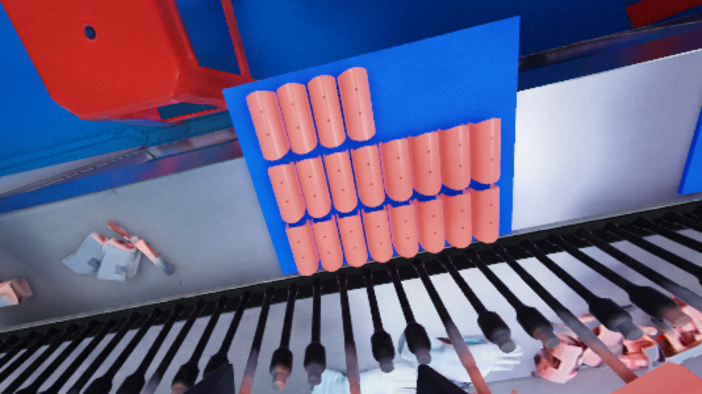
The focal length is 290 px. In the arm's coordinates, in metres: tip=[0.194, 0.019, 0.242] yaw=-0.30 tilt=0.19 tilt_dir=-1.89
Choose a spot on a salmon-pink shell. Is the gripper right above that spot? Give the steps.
Salmon-pink shell: at (660, 390)
Spot straight below the gripper: (324, 165)
Gap right in the picture ≈ 0.251 m
Gap up in the picture ≈ -0.113 m
Picture right, in the arm's axes = (cos(yaw), sin(yaw)) = (cos(-0.30), sin(-0.30)) = (0.955, -0.296)
Picture up, in the arm's axes = (-sin(yaw), cos(yaw)) = (0.296, 0.955)
Move = gap right × picture right + gap up × picture up = 0.251 × (0.955, -0.296) + (-0.113) × (0.296, 0.955) = (0.206, -0.182) m
Goal = tip + move = (0.194, 0.019) + (0.206, -0.182) = (0.400, -0.163) m
Length of the move = √(0.206² + (-0.182)²) = 0.275 m
Lined up (within 0.02 m)? 0.275 ≥ 0.02, so no
